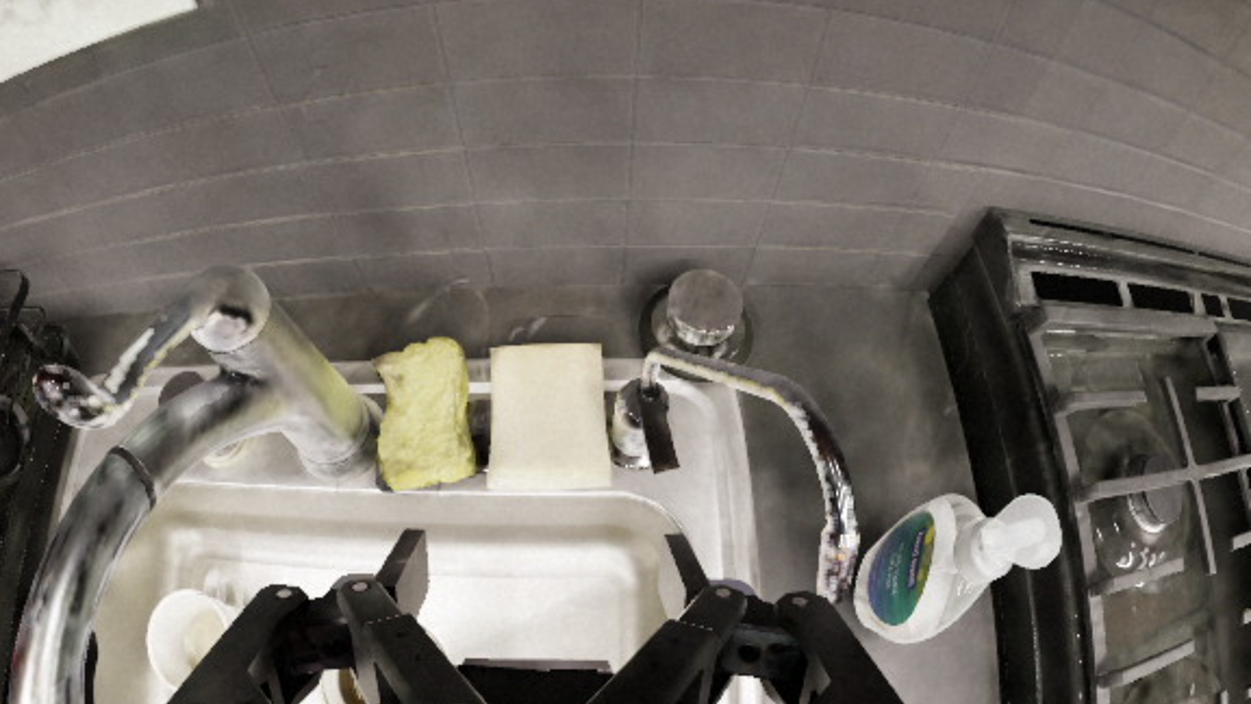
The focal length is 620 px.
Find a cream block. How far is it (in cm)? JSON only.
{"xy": [565, 446], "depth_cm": 37.3}
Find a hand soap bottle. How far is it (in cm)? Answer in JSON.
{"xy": [913, 566], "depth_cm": 28.7}
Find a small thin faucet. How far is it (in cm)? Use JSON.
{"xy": [785, 390], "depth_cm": 17.5}
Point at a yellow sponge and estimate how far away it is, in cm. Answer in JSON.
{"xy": [411, 426], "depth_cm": 39.3}
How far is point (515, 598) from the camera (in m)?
0.485
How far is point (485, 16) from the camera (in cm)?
25.4
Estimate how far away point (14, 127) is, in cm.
26.5
